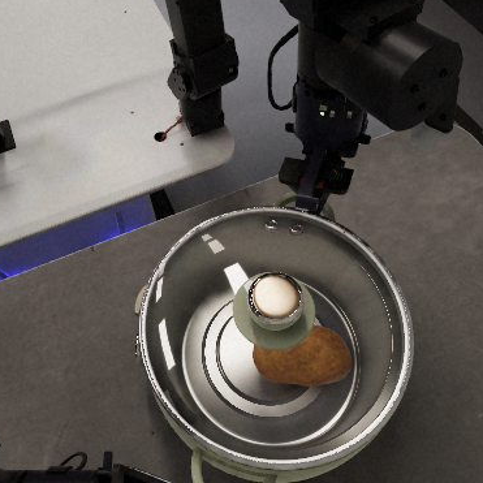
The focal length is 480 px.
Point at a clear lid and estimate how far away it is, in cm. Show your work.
Location: (274, 335)
Edges: (138, 337), (414, 337)
Size in pixels = 414 - 138 = 276 px
Actual size ≈ 23.5 cm
Distance from the camera = focal length × actual size / size in pixels = 480 × 23.5 / 276 = 40.9 cm
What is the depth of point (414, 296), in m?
0.574
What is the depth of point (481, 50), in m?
1.797
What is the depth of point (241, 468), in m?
0.388
